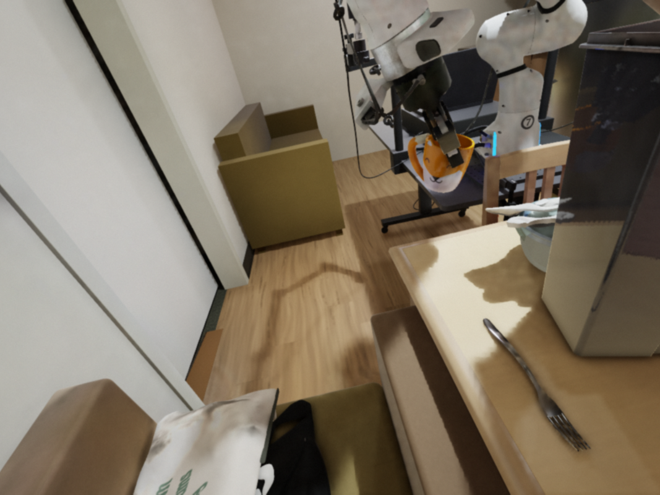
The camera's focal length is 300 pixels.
The image puts pixel [450, 199] at a depth of 0.876 meters.
From where the picture was taken, pixel [51, 309] is about 0.670 meters away.
Weighing the white cloth located at [545, 206] against the metal fork located at [552, 406] for camera distance, the nearer is the metal fork.
